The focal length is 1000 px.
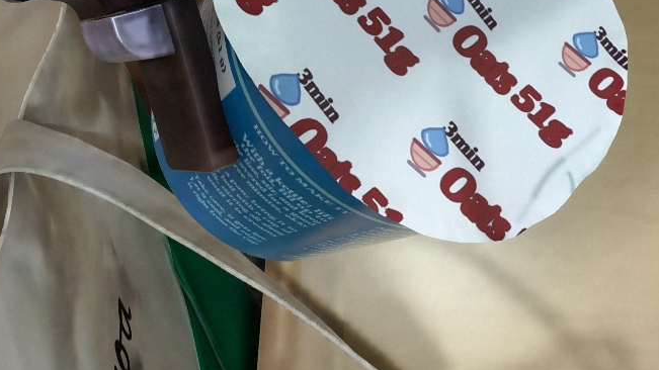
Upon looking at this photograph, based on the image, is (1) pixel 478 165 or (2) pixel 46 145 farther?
(2) pixel 46 145

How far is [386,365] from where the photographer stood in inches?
13.37

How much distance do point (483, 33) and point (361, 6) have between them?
1.19 inches

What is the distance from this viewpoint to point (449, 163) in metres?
0.198

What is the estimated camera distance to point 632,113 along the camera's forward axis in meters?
0.392

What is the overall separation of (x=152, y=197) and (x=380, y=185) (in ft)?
0.406

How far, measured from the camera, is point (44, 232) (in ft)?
1.084

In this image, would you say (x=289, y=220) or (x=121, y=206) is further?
(x=121, y=206)

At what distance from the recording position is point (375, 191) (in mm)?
186

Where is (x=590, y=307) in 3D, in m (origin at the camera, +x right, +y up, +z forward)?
(0.091, -0.043, 0.350)

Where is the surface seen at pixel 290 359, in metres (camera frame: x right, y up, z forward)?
(-0.013, -0.059, 0.341)

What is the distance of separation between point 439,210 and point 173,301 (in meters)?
0.284

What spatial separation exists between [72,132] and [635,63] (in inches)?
8.79

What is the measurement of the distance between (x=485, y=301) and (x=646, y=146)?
0.093m

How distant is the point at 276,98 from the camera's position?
181mm

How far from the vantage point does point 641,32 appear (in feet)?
1.355

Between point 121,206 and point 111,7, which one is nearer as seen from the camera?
point 111,7

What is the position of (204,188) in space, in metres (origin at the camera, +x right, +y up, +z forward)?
(-0.030, -0.001, 0.239)

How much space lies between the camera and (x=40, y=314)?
12.89 inches

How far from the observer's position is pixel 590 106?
219 mm

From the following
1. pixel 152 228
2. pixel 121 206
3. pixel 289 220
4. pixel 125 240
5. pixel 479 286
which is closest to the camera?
pixel 289 220

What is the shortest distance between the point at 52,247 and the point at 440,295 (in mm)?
134

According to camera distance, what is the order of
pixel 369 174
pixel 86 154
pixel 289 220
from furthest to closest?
pixel 86 154, pixel 289 220, pixel 369 174
